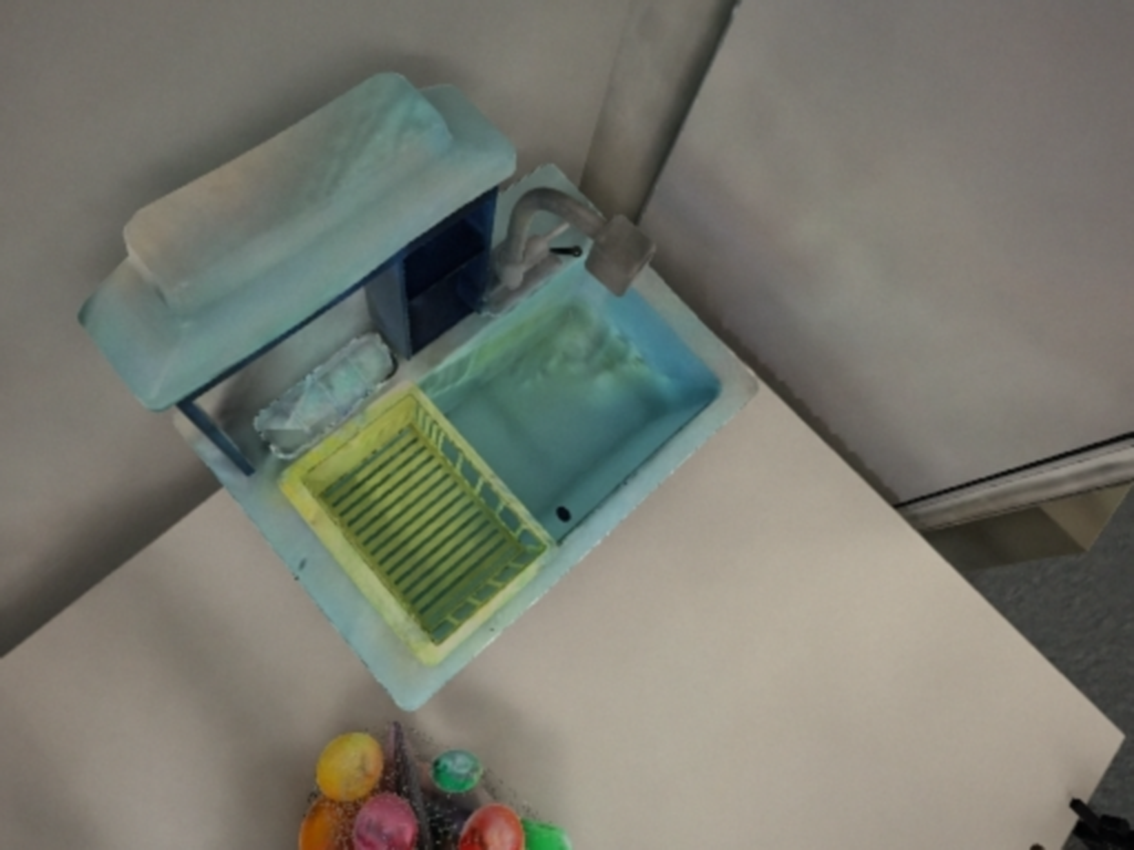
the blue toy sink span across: 13.2 inches.
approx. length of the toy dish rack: 7.2 inches.
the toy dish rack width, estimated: 5.1 inches.
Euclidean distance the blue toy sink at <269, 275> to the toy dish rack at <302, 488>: 8.7 inches.
